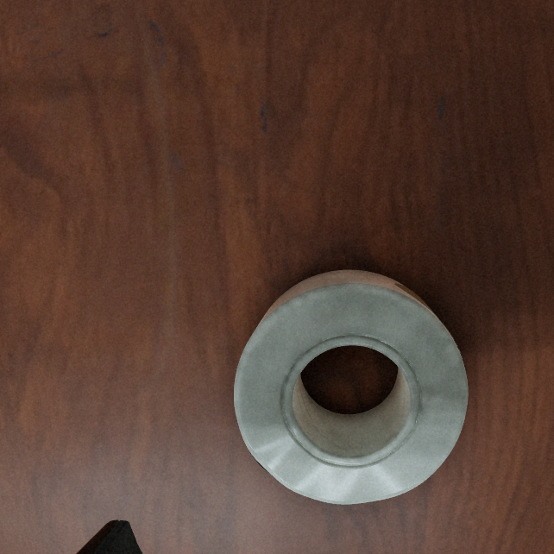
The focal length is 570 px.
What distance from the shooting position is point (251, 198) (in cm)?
14.7

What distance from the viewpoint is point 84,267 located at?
154 millimetres

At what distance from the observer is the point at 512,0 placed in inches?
5.21

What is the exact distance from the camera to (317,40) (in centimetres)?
14.0

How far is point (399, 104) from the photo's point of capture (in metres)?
0.140

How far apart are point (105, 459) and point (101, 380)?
0.025 meters

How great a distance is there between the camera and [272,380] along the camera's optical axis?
0.406 ft

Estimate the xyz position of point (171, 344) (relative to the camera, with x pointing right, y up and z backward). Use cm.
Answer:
(-2.9, -1.8, -15.4)

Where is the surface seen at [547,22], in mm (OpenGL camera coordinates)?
(70, 72, -132)

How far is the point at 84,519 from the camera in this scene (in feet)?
0.542

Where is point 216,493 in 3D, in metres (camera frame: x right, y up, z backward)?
(-0.019, -0.063, -0.159)

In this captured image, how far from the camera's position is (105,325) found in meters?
0.155

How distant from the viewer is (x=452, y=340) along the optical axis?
119 mm

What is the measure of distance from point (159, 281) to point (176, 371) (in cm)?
2.5

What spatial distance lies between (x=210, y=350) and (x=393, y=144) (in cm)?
7.3
